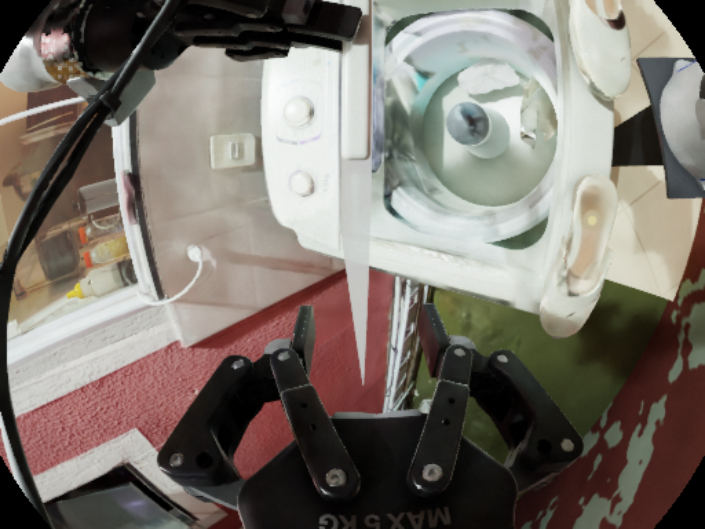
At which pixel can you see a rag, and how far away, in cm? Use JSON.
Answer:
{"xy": [544, 121], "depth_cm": 48.3}

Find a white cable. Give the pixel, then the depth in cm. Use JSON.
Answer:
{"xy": [194, 254], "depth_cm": 52.4}

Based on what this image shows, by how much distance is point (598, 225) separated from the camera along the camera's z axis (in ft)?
0.850

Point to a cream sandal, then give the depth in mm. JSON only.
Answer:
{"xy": [583, 263], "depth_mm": 301}

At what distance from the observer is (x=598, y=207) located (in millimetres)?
251

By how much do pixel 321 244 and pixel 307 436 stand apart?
552 mm

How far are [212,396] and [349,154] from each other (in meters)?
0.131

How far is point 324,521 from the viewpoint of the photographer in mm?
49

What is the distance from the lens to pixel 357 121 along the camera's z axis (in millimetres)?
135

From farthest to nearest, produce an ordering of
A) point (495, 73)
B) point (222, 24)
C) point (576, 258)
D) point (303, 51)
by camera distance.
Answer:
point (495, 73), point (303, 51), point (576, 258), point (222, 24)

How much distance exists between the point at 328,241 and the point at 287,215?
10.5 centimetres

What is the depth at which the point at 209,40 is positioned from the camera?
0.117 metres

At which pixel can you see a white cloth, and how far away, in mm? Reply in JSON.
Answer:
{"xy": [486, 76], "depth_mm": 548}

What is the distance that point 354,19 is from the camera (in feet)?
0.346

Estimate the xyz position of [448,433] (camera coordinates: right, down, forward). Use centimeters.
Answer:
(2.8, 5.0, 6.8)

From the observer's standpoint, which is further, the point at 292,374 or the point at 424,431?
the point at 292,374

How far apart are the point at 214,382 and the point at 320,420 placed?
0.045 m

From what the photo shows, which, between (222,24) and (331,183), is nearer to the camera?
(222,24)

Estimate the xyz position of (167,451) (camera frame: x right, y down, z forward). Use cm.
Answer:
(-5.8, 5.9, 5.9)

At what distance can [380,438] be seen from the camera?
0.074 m

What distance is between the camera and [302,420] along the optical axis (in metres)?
0.073
